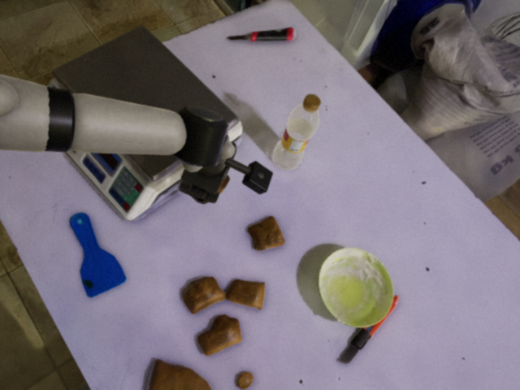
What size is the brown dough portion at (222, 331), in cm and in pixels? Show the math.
True size ~ 8.4 cm
Edge pixels: (198, 342), (239, 324)
Size in the image = sqrt((239 - 198)**2 + (342 - 324)**2) = 45 px
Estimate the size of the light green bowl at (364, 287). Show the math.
True size ~ 16.0 cm
Edge pixels: (355, 248), (355, 327)
Size in the image = 327 - 248 = 79 px
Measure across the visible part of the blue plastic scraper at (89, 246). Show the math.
True size ~ 17.5 cm
Edge pixels: (75, 214), (108, 290)
Size in the image = sqrt((108 - 75)**2 + (290 - 214)**2) = 83 px
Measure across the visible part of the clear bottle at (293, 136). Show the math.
True size ~ 5.8 cm
Edge pixels: (283, 132), (307, 143)
Size in the image = sqrt((307 - 283)**2 + (143 - 132)**2) = 26 px
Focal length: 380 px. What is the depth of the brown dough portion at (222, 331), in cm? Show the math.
Distance = focal length * true size / size in the image = 380 * 8.4 / 45 = 70.9 cm
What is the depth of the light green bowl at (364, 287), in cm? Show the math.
Distance = focal length * true size / size in the image = 380 * 16.0 / 79 = 77.0 cm
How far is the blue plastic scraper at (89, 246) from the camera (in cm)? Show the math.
Distance = focal length * true size / size in the image = 380 * 17.5 / 83 = 80.1 cm
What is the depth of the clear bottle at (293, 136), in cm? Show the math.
Distance = focal length * true size / size in the image = 380 * 5.8 / 26 = 84.8 cm
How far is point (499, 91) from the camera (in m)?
1.455
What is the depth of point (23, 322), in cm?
150.2
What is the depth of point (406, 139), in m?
1.016
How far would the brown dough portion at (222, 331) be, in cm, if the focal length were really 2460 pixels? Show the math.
Distance = focal length * true size / size in the image = 2460 * 8.4 / 45 = 459.2 cm
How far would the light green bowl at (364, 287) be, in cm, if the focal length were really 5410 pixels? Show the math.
Distance = focal length * true size / size in the image = 5410 * 16.0 / 79 = 1095.7 cm
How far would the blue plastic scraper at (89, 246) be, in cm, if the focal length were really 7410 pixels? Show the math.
Distance = focal length * true size / size in the image = 7410 * 17.5 / 83 = 1562.3 cm
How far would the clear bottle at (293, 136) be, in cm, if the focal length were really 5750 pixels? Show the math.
Distance = focal length * true size / size in the image = 5750 * 5.8 / 26 = 1282.7 cm
